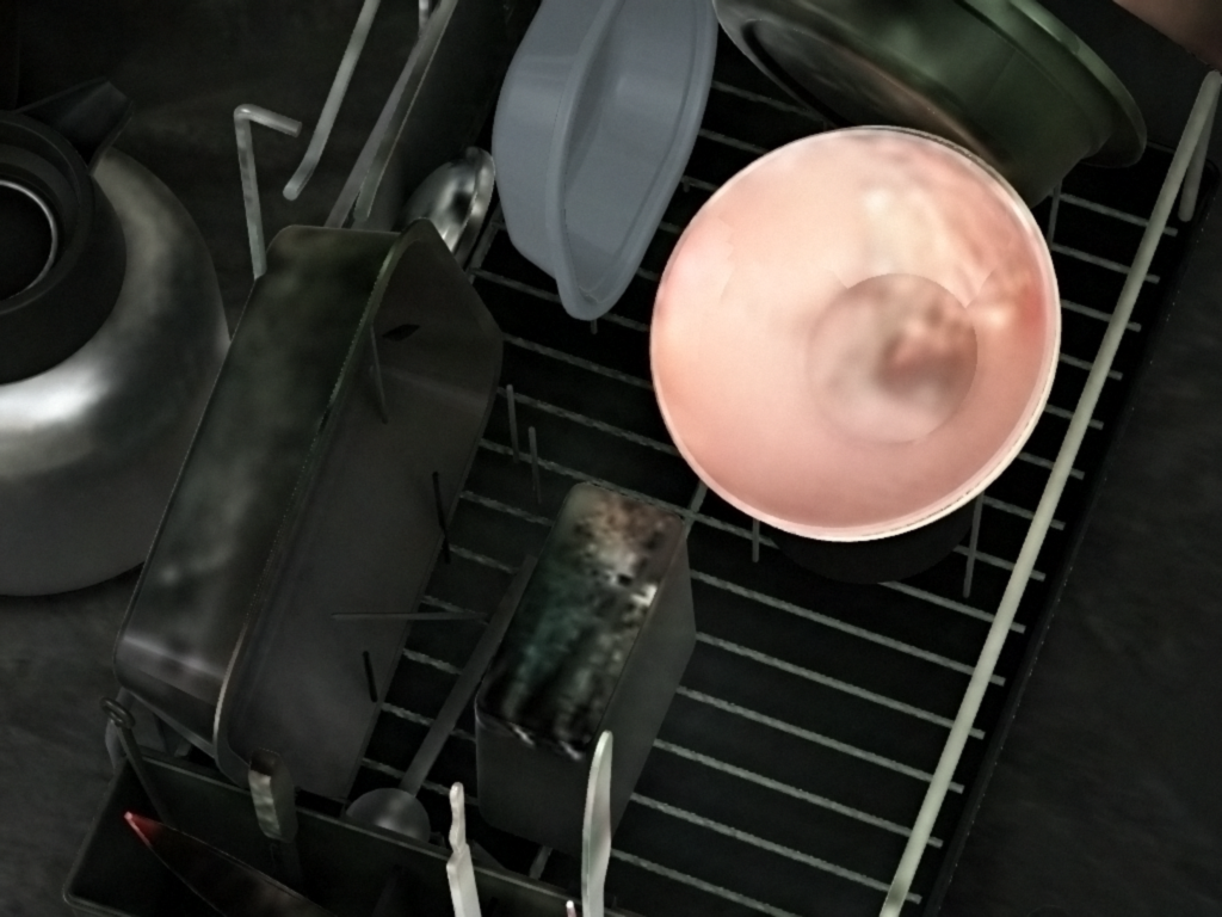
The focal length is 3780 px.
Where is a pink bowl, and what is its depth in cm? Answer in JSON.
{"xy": [934, 322], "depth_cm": 137.2}
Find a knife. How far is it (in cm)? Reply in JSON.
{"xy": [211, 871], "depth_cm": 119.7}
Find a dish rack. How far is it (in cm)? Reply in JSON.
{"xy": [1205, 102], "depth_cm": 140.2}
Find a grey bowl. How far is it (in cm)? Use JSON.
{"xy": [624, 86], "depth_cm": 150.1}
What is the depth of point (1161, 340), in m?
1.531
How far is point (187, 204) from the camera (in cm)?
157.2
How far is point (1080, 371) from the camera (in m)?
1.502
